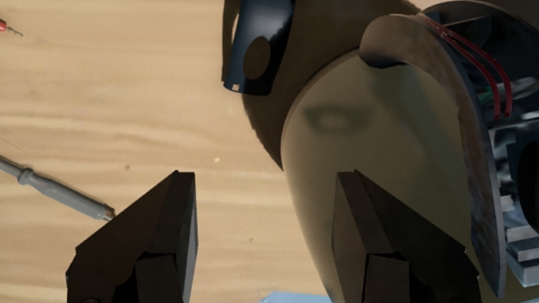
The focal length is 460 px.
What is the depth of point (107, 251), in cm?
10.2
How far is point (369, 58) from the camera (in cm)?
26.5
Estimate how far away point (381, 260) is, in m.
0.098
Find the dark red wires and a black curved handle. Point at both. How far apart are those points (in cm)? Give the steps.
Dark red wires: pixel (480, 68), depth ≈ 14.0 cm
Black curved handle: pixel (260, 16), depth ≈ 27.8 cm
Difference in the image plane ≈ 7.5 cm
Depth difference = 27.8 − 14.0 = 13.8 cm
Distance = √(difference in the image plane² + depth difference²) = √(7.5² + 13.8²) = 15.7 cm
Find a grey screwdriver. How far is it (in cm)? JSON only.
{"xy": [65, 197], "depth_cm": 34.8}
